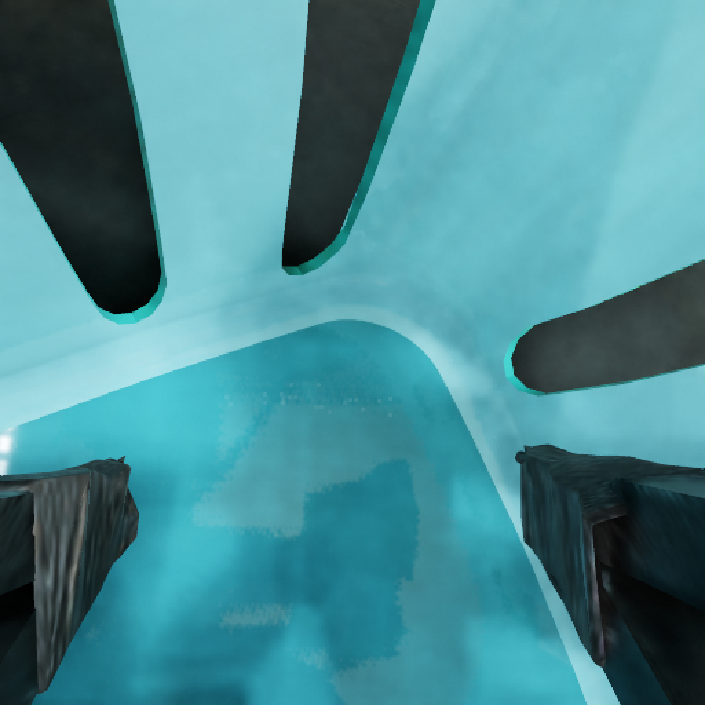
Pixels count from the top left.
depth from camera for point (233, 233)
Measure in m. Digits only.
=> 0.100
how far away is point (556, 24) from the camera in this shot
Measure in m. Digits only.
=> 0.075
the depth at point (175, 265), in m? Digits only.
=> 0.103
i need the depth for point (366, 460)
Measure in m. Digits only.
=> 0.129
